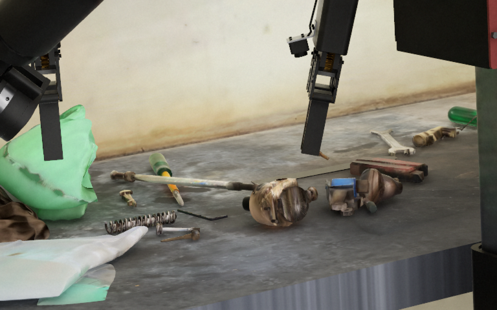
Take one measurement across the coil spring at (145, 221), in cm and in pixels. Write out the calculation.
Actual size ≈ 9.4 cm
Opposite edges: (105, 228), (176, 216)
Apparent size = √((176 - 105)² + (228 - 216)²) = 72 px
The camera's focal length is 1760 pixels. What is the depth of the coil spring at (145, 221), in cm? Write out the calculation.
Depth = focal length · actual size / apparent size = 1760 · 9.4 / 72 = 229.8 cm
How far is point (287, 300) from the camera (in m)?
1.99
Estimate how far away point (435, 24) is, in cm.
180.2
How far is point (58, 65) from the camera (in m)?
2.08
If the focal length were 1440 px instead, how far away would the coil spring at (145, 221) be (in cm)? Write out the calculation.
Depth = focal length · actual size / apparent size = 1440 · 9.4 / 72 = 188.0 cm
